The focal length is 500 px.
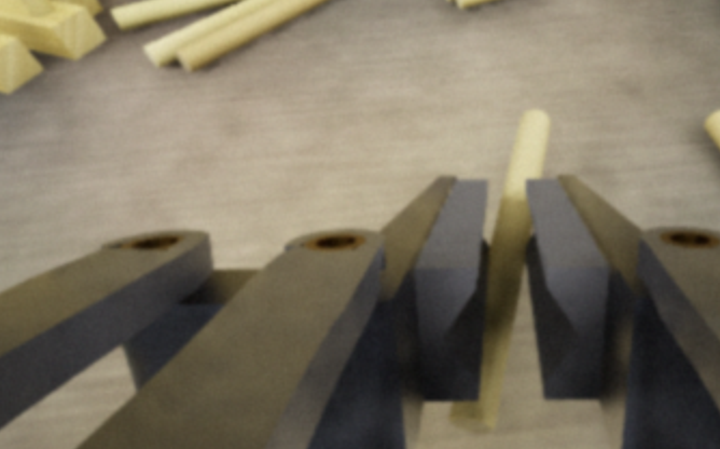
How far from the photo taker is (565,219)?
0.249ft

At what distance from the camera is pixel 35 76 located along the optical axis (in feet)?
0.893

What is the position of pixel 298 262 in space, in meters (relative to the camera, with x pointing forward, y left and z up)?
(0.049, 0.004, -0.004)

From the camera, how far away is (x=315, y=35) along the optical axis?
0.254m

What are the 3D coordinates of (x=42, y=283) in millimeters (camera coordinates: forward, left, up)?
(50, 23, -5)

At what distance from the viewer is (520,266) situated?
0.110 meters

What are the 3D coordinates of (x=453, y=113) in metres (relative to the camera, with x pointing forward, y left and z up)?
(0.198, -0.042, 0.043)

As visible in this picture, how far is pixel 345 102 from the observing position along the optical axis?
21.7 cm

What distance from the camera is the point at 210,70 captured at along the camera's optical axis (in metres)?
0.251

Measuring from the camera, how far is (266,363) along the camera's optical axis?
0.101 feet

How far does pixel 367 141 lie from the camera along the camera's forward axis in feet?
0.650

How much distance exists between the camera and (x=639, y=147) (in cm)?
16.3
